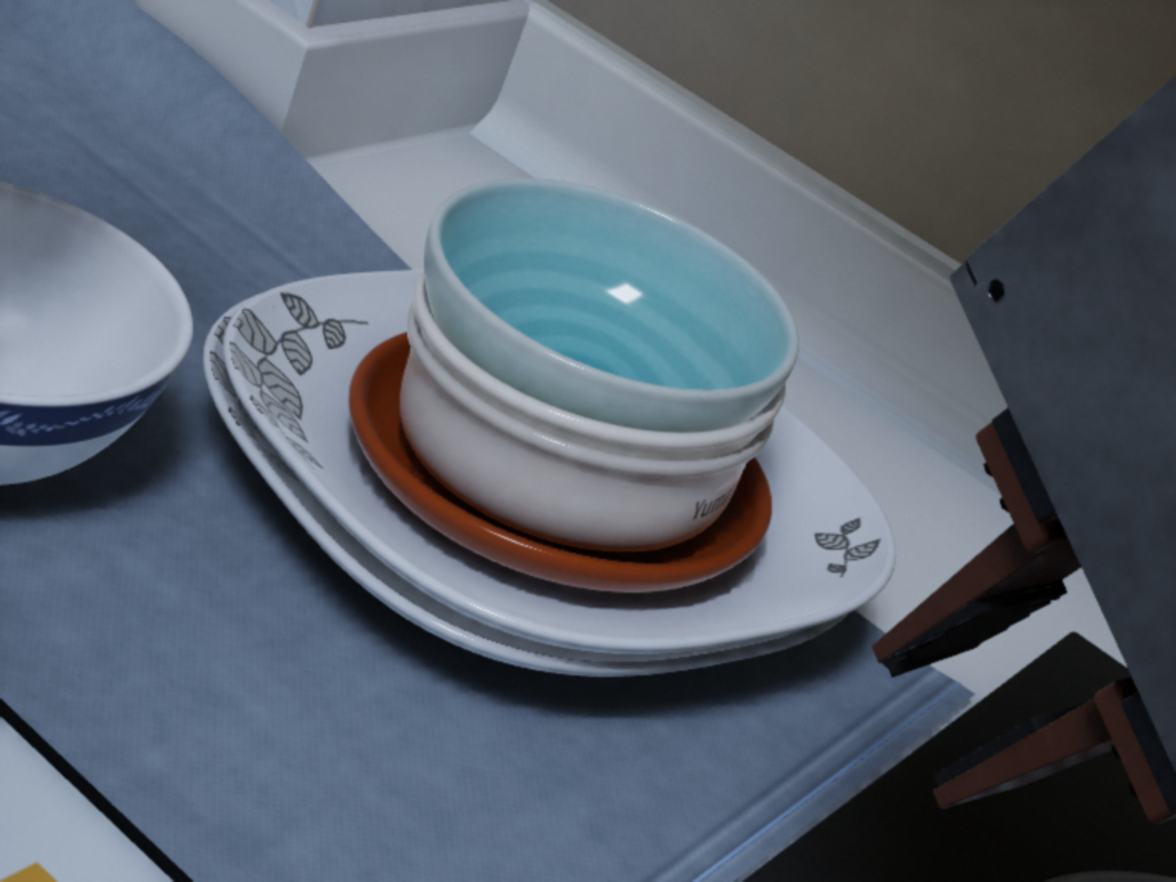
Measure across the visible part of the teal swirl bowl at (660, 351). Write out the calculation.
Actual span ≈ 11.6 cm
Opposite edges: (424, 246), (792, 368)
Span in pixels = √((792 - 424)² + (368 - 246)²) = 388 px
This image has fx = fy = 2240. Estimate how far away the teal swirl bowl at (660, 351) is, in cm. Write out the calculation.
Distance = focal length · actual span / span in pixels = 2240 · 11.6 / 388 = 67.0 cm
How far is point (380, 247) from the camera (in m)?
0.853
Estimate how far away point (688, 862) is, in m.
0.620
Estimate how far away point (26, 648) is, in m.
0.599
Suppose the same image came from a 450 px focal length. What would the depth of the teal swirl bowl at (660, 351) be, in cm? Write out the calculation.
Distance = focal length · actual span / span in pixels = 450 · 11.6 / 388 = 13.5 cm
